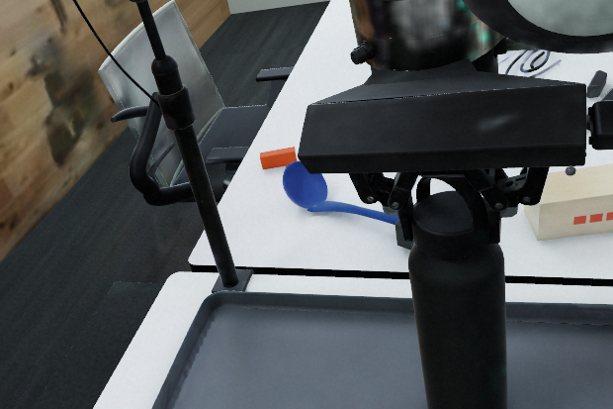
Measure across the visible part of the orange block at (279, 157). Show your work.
Actual size ≈ 6.4 cm
Opposite edges: (261, 161), (296, 155)
Size in the image = √((296 − 261)² + (161 − 155)²) = 36 px
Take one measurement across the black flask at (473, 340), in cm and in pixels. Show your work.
Actual size ≈ 7.2 cm
Opposite edges: (418, 342), (506, 340)
Size in the image = √((506 − 418)² + (342 − 340)²) = 88 px
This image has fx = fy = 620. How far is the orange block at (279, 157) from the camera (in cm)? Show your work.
Distance from the camera = focal length × actual size / size in the image = 620 × 6.4 / 36 = 110.2 cm
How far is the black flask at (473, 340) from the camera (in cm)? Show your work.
Distance from the camera = focal length × actual size / size in the image = 620 × 7.2 / 88 = 50.7 cm
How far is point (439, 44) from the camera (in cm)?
33.1
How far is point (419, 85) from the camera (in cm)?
33.6
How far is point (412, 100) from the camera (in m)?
0.33
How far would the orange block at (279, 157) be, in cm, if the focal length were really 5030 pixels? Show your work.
Distance from the camera = focal length × actual size / size in the image = 5030 × 6.4 / 36 = 894.2 cm
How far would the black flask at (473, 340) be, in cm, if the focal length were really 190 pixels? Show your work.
Distance from the camera = focal length × actual size / size in the image = 190 × 7.2 / 88 = 15.5 cm
